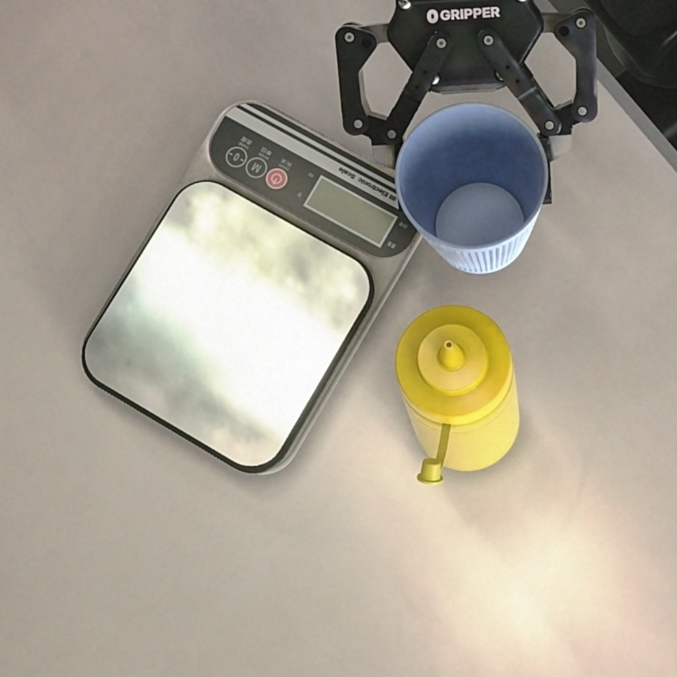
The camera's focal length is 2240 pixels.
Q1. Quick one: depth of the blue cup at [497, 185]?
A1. 1.30 m

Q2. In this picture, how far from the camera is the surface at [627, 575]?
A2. 1.31 m

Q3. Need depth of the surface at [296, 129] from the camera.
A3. 1.36 m

